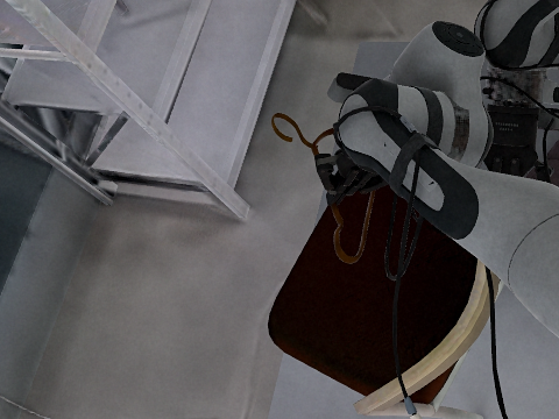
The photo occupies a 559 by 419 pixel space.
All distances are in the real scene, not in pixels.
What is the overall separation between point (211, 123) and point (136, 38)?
1.558ft

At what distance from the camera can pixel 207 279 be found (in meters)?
3.048

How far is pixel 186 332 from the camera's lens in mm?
2998

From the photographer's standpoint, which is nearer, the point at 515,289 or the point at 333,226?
the point at 515,289

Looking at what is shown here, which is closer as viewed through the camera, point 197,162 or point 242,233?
point 197,162

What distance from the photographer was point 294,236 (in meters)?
2.988

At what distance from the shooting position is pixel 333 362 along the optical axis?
151.9cm

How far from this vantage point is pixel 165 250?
3.159 m

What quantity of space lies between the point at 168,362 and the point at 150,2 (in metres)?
1.176

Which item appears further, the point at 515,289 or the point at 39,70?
the point at 39,70

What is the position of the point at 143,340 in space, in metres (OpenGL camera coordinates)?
(-0.465, -0.450, -3.048)

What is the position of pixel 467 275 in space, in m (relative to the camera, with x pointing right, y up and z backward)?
(0.310, -0.109, -1.447)

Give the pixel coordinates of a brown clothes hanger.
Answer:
(354, 258)

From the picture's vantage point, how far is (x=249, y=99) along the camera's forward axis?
9.969 ft

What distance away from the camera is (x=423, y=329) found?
145.8cm

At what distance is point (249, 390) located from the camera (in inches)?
111.40

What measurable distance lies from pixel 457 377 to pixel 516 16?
953 millimetres

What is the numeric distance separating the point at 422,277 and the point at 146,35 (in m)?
1.502
